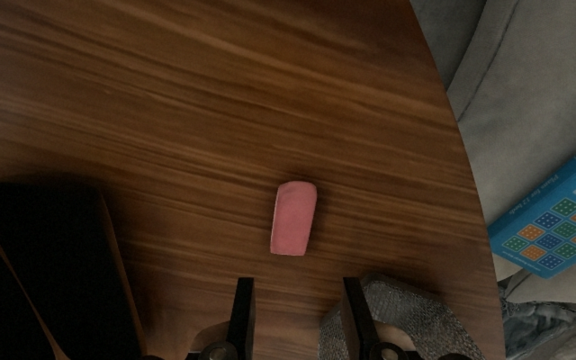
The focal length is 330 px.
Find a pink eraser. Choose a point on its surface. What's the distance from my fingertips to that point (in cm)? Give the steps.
Where the fingertips would meet: pixel (298, 293), depth ≈ 15.0 cm
Pink eraser: pixel (292, 241), depth ≈ 18.9 cm
Ahead = object depth − fingertip depth = 18.9 − 15.0 = 3.9 cm
Right of the fingertips ≈ -0.3 cm
Down from the fingertips ≈ -1.6 cm
Distance = √(ahead² + right² + down²) = √(3.9² + (-0.3)² + (-1.6)²) = 4.2 cm
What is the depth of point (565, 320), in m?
1.004
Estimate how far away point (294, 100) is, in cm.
15.4
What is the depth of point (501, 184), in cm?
58.7
